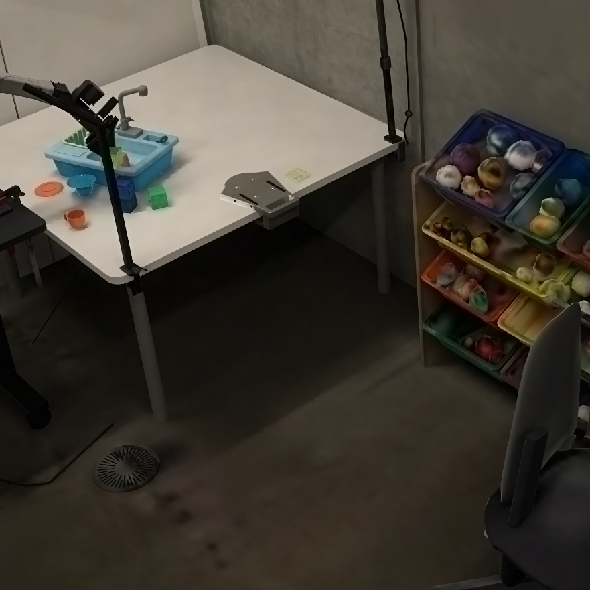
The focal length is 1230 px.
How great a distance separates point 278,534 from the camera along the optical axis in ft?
12.028

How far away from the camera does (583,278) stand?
3527 mm

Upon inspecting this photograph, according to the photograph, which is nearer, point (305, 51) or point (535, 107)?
point (535, 107)

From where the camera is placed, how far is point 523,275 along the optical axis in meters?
3.631

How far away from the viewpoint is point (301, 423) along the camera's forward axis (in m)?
4.063

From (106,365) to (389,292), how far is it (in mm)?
1083

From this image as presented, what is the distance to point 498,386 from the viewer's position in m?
4.123

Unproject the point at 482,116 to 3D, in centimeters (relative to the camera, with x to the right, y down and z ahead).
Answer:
(58.8, -55.8, 384.2)

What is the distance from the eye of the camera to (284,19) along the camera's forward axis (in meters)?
4.565

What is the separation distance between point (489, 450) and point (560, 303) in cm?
61.2

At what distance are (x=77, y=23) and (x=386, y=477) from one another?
2.092 metres

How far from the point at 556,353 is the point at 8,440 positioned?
1.997m

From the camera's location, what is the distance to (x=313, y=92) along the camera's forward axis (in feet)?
15.057

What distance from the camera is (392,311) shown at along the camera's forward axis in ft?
14.834

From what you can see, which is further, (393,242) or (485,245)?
(393,242)

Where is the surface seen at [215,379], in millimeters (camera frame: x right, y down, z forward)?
(-275, 294, 4296)
